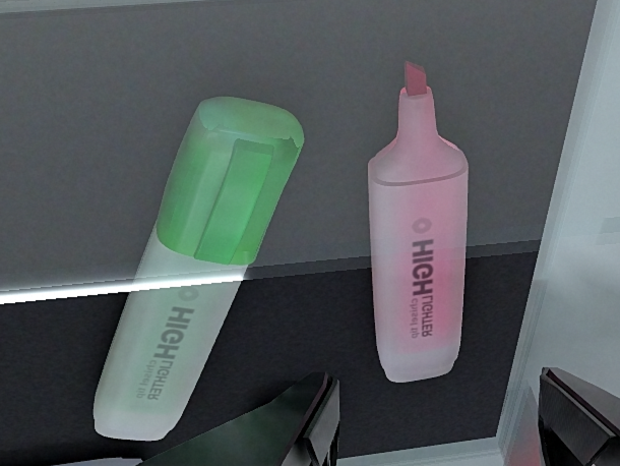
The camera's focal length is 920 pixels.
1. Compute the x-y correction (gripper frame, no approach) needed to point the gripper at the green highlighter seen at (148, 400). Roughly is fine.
left 8 cm, down 3 cm
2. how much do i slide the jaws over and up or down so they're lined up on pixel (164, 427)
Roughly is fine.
left 8 cm, down 4 cm
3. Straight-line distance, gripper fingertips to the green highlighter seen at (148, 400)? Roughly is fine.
9 cm
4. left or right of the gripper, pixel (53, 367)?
left
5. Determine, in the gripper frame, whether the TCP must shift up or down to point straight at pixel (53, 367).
down
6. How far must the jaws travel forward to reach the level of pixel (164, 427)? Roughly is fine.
5 cm
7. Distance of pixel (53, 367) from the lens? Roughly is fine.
26 cm
